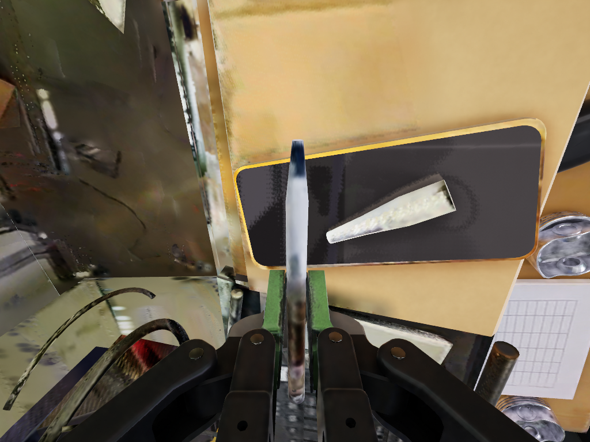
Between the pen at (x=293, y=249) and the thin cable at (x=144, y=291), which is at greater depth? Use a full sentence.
Of the pen at (x=293, y=249) and the thin cable at (x=144, y=291), the more distant from the viewpoint is the thin cable.

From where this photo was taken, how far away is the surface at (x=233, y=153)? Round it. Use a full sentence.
The range from the camera to the surface at (x=233, y=153) is 21cm.

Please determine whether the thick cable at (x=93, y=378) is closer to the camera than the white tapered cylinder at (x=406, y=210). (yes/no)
No.

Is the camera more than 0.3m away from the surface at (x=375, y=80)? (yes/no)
No.

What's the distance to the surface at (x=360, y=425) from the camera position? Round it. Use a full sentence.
Seen from the camera, the surface at (x=360, y=425) lies at a depth of 7cm.

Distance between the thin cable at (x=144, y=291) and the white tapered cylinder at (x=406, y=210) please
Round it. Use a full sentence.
The real-world distance between the thin cable at (x=144, y=291) and the white tapered cylinder at (x=406, y=210) is approximately 35cm.

